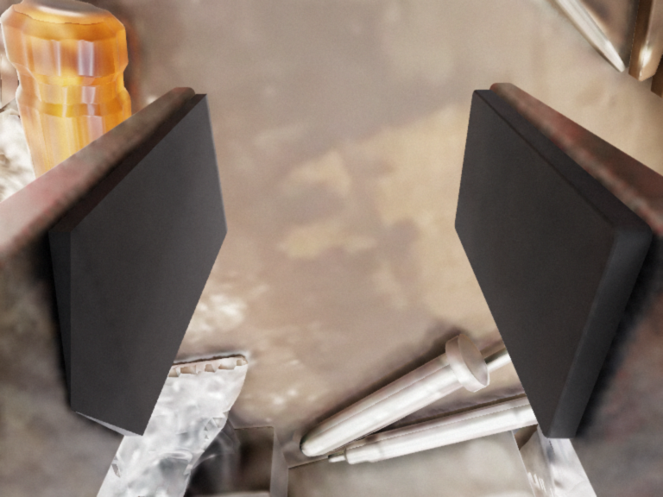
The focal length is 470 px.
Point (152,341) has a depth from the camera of 6 cm.
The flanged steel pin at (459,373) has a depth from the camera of 20 cm.
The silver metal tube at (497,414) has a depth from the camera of 25 cm.
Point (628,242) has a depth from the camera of 4 cm.
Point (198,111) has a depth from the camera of 8 cm.
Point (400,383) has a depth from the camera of 23 cm.
